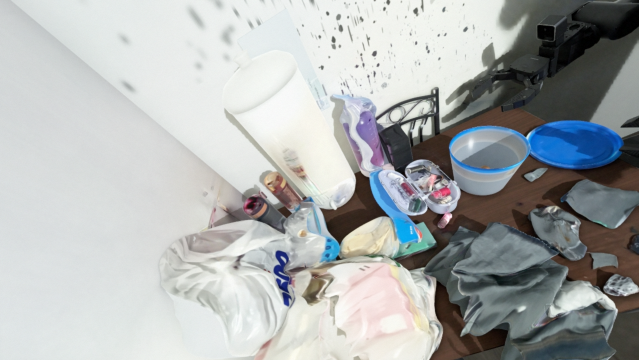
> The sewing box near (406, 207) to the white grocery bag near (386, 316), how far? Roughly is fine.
roughly 0.30 meters
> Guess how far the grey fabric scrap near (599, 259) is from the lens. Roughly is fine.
roughly 0.46 meters
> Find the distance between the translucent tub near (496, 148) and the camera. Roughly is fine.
roughly 0.64 meters
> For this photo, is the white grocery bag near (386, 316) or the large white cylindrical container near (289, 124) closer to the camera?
the white grocery bag
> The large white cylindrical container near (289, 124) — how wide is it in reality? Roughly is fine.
roughly 0.20 meters
